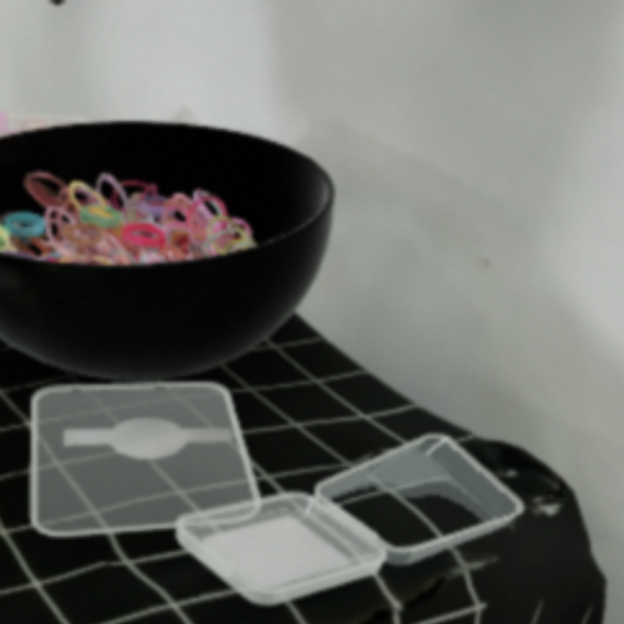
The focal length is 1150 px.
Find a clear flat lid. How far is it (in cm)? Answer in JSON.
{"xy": [158, 442], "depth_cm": 45.7}
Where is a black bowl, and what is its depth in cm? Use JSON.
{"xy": [204, 302], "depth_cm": 44.6}
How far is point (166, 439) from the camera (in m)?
0.460
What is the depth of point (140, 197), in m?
0.568
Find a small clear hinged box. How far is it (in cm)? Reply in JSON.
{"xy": [259, 560], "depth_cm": 37.2}
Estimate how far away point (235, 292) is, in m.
0.451
